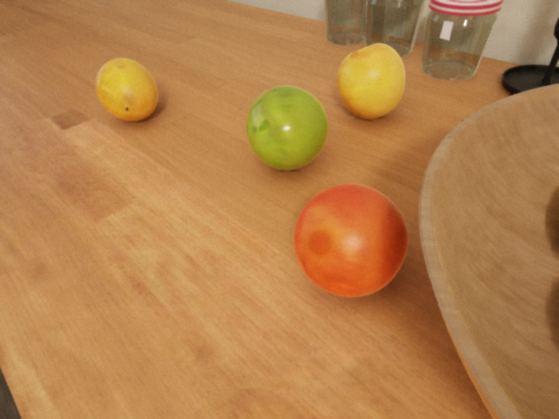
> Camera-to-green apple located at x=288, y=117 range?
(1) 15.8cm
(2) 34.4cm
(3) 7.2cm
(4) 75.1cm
2
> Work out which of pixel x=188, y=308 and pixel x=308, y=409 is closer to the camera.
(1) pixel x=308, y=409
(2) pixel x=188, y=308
1
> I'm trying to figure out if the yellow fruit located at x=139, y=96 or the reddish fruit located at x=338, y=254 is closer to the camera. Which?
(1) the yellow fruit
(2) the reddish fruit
2
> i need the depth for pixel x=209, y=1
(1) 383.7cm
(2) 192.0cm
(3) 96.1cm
3
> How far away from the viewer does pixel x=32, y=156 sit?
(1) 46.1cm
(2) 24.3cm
1
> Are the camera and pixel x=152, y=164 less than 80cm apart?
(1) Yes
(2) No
1
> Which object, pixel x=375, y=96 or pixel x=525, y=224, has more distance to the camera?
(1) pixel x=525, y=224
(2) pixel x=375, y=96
2
